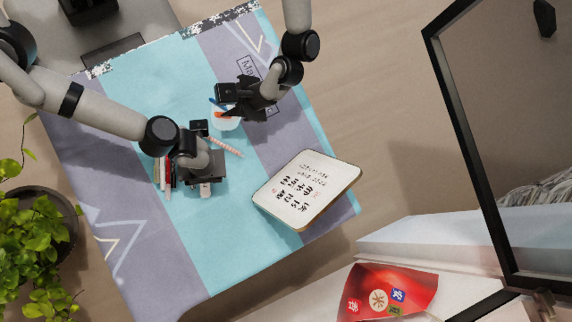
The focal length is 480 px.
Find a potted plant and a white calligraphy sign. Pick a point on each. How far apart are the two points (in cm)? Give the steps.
Potted plant: at (43, 235), depth ≈ 115.2 cm
White calligraphy sign: at (315, 172), depth ≈ 110.5 cm
Offset in the image plane ≈ 66.9 cm
Depth offset = 115.2 - 110.5 = 4.7 cm
Distance = sqrt(offset in the image plane^2 + depth offset^2) = sqrt(66.9^2 + 4.7^2) = 67.1 cm
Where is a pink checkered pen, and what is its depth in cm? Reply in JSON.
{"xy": [213, 139], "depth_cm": 117.2}
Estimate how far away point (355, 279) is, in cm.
107.5
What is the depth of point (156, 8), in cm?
156.9
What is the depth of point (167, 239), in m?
1.13
